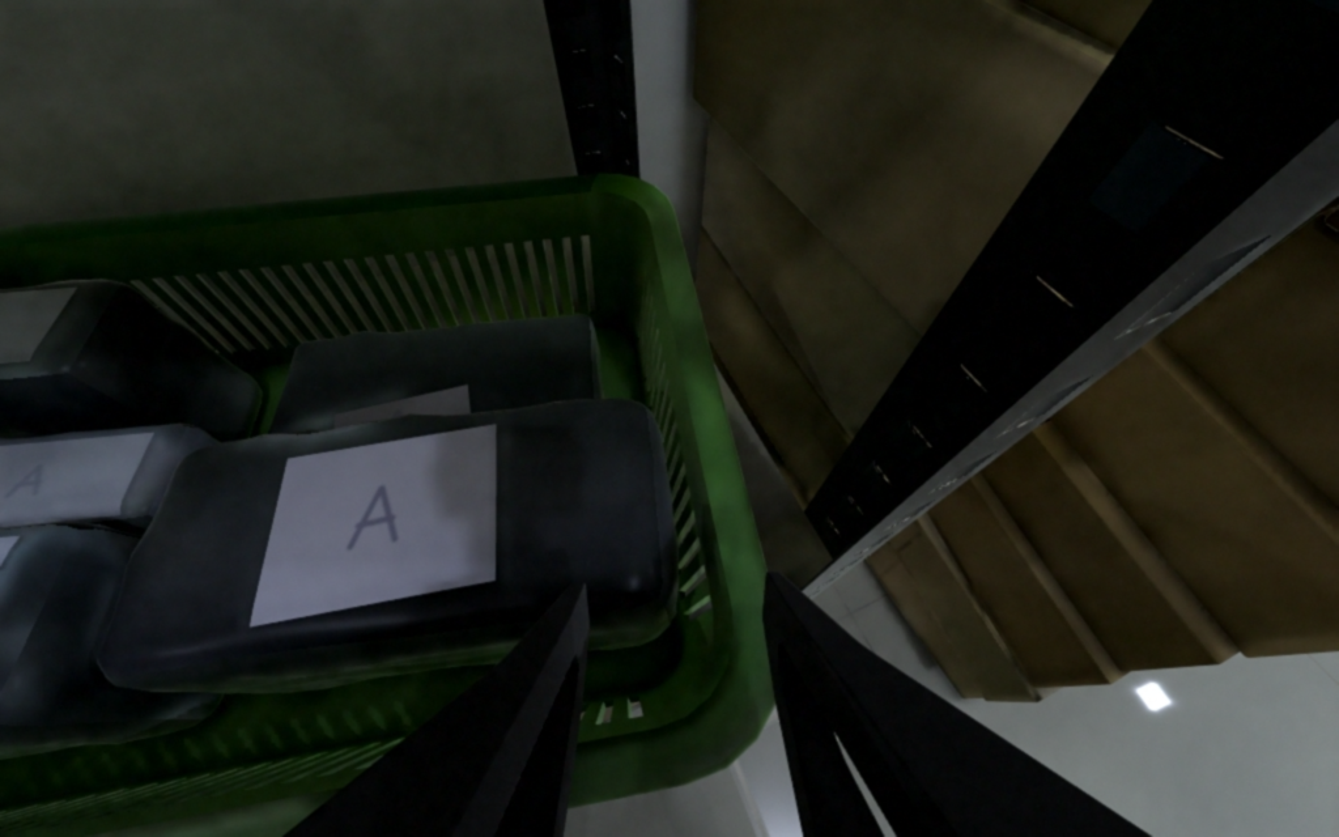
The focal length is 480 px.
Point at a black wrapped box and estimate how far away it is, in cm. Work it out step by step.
Position in the image: (334, 576)
Opposite edges: (121, 584), (672, 509)
Apparent size = sqrt((672 - 121)**2 + (584 - 509)**2) = 556 px
Physical size ~ 17.7 cm
Depth = focal length * physical size / apparent size = 480 * 17.7 / 556 = 15.3 cm
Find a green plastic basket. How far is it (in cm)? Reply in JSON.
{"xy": [709, 672], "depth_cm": 15.0}
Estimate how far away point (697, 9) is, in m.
0.28
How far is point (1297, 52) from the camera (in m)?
0.06
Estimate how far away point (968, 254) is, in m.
0.18
